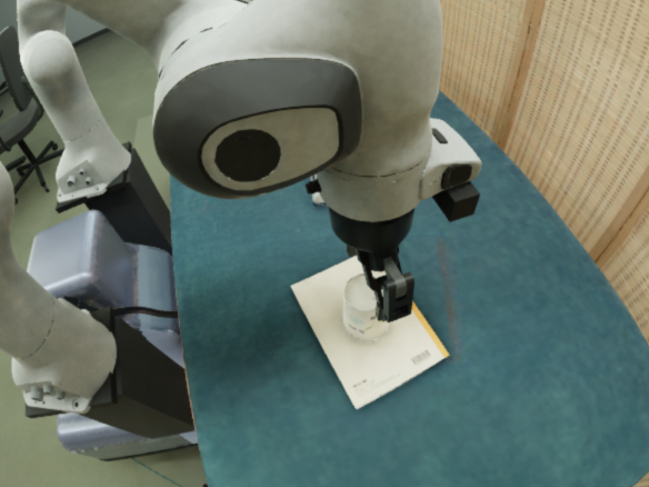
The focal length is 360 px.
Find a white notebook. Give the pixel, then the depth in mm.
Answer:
(357,373), 460 mm

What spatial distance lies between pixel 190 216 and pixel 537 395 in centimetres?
66.4

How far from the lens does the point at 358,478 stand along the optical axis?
15.08 inches

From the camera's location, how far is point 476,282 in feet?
1.744

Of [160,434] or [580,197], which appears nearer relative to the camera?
[160,434]

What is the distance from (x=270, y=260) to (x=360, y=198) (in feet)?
1.207

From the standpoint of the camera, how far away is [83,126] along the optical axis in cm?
63.6

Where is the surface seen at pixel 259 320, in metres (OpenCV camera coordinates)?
(-0.097, 0.115, 0.528)

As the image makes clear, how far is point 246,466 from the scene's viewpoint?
401 mm

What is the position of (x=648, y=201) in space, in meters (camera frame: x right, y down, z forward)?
(0.712, -0.093, 0.572)

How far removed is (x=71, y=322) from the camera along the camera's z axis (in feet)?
1.378

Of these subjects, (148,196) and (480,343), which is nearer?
(480,343)

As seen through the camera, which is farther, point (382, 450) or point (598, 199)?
point (598, 199)

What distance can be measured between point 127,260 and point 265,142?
2.425 feet

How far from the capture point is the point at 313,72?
0.510 ft

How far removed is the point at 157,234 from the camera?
91.6 cm

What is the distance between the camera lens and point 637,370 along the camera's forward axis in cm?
39.9

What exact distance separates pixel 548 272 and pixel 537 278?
2.7 cm
